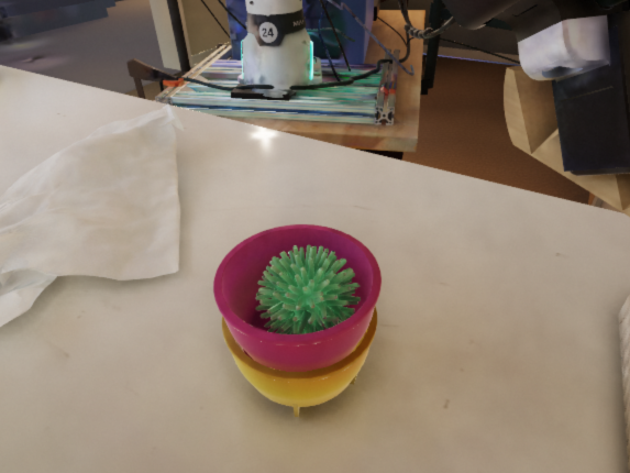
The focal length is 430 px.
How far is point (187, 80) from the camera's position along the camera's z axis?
0.973 m

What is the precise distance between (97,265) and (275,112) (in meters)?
0.716

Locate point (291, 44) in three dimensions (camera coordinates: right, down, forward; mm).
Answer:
(-45, -376, 832)

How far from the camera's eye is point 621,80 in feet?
0.330

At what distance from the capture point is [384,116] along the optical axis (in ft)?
2.806

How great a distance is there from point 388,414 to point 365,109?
75.2 centimetres

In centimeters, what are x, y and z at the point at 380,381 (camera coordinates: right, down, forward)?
(2.7, 6.0, 18.1)

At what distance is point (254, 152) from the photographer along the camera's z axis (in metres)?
0.348

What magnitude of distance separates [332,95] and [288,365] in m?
0.848

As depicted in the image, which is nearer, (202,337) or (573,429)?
(573,429)

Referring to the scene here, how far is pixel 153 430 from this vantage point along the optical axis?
0.543ft

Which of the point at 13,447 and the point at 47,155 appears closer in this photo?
the point at 13,447

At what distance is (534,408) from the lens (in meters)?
0.171

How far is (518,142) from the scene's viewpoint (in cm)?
14.5

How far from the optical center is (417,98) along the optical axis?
97.1 cm

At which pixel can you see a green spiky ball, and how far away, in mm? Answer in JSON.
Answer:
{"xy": [296, 311], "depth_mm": 150}

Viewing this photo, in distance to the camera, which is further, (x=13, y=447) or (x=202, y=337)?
(x=202, y=337)

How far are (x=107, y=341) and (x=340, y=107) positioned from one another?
0.736 metres

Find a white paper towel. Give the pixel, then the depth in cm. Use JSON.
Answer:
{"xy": [124, 200], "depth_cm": 27.1}
